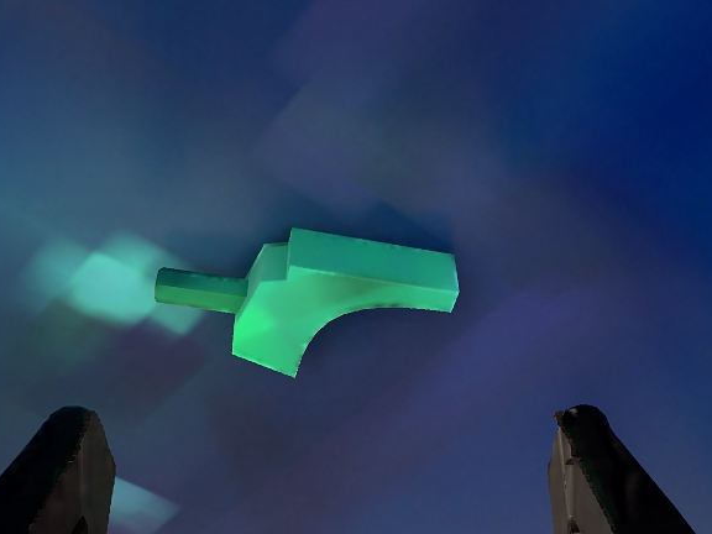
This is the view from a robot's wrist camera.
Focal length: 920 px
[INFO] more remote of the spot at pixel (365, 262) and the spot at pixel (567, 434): the spot at pixel (365, 262)
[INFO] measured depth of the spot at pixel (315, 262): 133 mm
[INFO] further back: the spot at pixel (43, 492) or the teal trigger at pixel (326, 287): the teal trigger at pixel (326, 287)
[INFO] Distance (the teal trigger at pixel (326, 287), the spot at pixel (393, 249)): 13 mm
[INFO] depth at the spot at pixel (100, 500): 119 mm
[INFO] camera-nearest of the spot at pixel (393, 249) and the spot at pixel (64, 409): the spot at pixel (64, 409)
